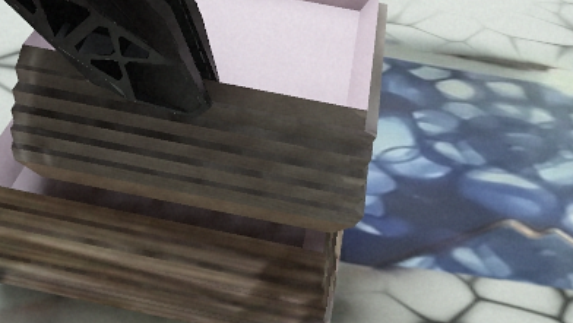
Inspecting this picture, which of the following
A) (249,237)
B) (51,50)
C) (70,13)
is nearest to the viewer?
(70,13)

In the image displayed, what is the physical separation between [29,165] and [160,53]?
6.5 centimetres

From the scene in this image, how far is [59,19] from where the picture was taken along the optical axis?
26.2cm

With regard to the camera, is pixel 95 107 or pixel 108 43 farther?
pixel 95 107

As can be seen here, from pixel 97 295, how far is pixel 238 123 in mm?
78

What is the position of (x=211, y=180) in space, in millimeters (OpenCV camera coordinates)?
(-21, 5, 298)

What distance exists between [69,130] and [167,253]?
48mm

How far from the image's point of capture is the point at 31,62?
286 mm

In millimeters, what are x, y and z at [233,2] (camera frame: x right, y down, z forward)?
(-18, -52, 353)

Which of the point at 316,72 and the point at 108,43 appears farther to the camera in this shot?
the point at 316,72

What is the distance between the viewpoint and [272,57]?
0.320 meters

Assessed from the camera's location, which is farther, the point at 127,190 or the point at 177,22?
the point at 127,190

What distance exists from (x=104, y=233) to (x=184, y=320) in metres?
0.039

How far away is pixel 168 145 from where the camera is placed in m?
0.292

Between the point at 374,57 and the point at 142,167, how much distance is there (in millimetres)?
81

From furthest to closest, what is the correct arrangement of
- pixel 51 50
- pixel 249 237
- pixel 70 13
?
pixel 249 237 → pixel 51 50 → pixel 70 13

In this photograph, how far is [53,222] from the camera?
12.30 inches

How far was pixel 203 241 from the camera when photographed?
31.0 centimetres

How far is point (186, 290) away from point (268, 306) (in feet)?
0.082

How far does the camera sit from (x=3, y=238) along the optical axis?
1.043 ft

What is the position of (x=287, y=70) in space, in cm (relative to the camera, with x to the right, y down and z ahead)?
(0.0, -2.7, 31.4)

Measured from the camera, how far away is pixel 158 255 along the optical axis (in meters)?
0.314

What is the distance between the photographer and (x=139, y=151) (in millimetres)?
295
